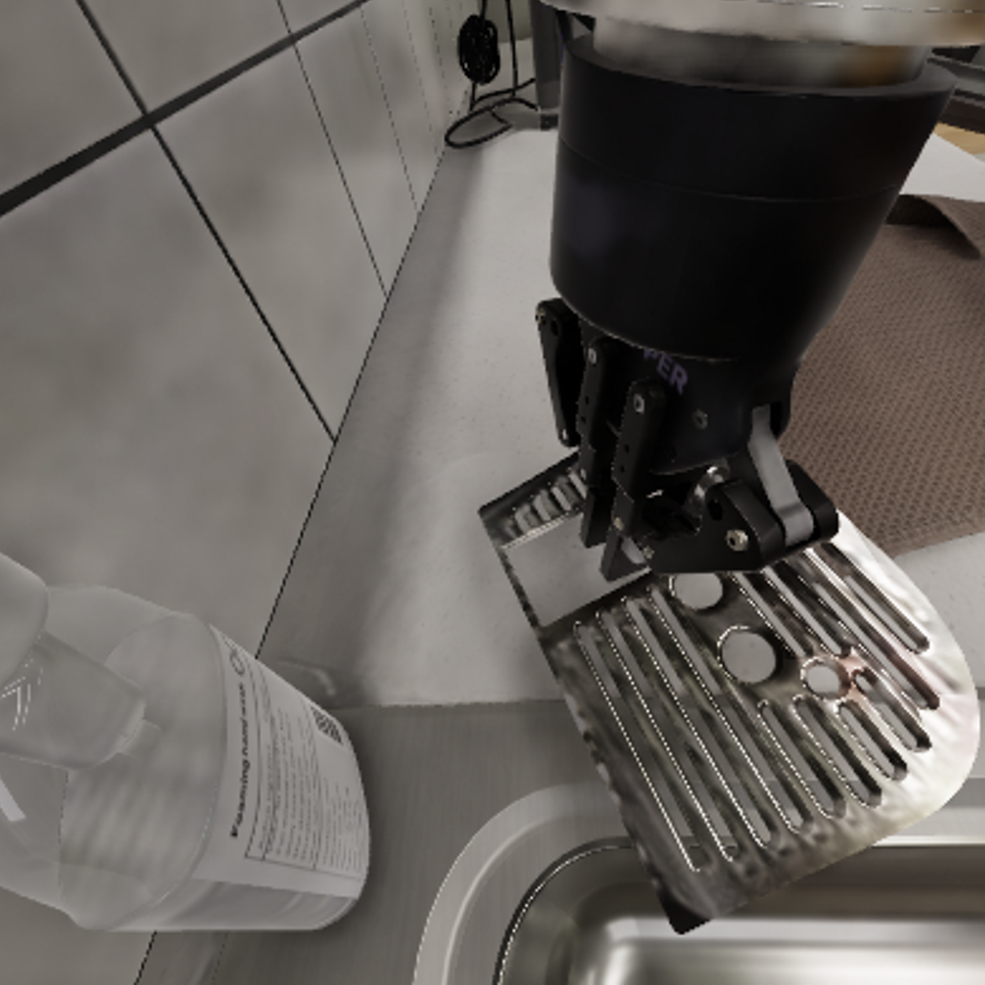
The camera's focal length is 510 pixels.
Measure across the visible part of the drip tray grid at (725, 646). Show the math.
Physical size ≈ 13.2 cm
Opposite edges: (573, 719), (896, 566)
Size in pixels = √((896 - 573)² + (719 - 566)²) = 357 px
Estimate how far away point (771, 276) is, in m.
0.098
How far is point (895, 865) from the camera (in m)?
0.211
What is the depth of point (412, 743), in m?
0.227
